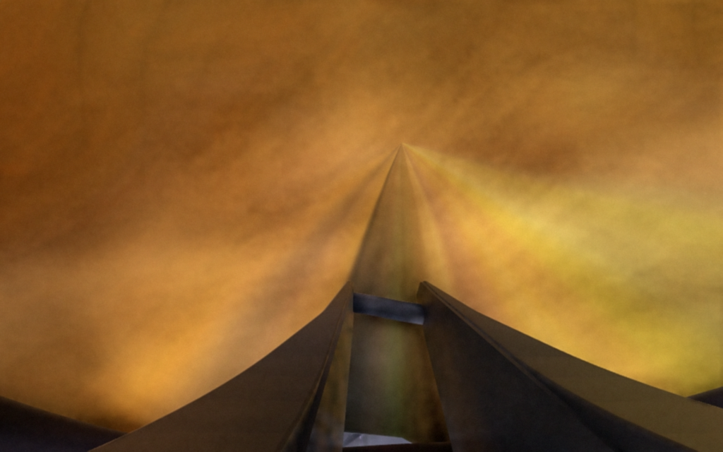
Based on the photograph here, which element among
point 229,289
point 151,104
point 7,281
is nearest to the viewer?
point 7,281

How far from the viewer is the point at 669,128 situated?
0.273ft

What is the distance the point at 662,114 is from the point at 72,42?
0.182 m

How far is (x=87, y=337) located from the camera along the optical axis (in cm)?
8.4

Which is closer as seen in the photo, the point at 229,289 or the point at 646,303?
the point at 646,303

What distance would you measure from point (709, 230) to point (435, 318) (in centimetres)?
9.0

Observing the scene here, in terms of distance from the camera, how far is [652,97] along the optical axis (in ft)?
0.277

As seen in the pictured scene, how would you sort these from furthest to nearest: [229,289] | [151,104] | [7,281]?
[229,289] → [151,104] → [7,281]

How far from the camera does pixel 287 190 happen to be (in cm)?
13.2

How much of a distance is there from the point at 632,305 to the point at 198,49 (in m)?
0.187

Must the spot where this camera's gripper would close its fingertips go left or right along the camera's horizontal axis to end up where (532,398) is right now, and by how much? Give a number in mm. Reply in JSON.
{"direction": "right", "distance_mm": 18}

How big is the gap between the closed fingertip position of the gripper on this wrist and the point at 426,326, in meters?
0.024

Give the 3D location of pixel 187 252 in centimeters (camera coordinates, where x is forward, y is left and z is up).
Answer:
(11.0, 7.8, -1.2)

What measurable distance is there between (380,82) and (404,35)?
0.020 meters

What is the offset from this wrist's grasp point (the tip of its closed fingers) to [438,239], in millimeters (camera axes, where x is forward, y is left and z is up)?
(19, -30, 20)

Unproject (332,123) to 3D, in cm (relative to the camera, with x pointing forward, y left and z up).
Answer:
(12.6, 1.5, 5.3)

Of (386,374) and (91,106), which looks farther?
(386,374)

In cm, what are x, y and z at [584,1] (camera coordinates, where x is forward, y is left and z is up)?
(8.1, -7.4, 7.4)

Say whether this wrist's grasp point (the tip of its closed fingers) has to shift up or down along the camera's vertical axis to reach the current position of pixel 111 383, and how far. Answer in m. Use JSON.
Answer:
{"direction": "down", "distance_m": 0.027}

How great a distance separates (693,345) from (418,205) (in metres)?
0.103

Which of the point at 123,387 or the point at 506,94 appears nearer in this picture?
the point at 123,387

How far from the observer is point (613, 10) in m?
0.079

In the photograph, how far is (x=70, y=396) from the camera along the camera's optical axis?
0.259 feet

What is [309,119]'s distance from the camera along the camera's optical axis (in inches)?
4.90

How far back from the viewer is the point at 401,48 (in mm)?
108

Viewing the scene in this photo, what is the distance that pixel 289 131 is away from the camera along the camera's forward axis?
0.409ft

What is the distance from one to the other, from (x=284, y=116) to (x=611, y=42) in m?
0.130
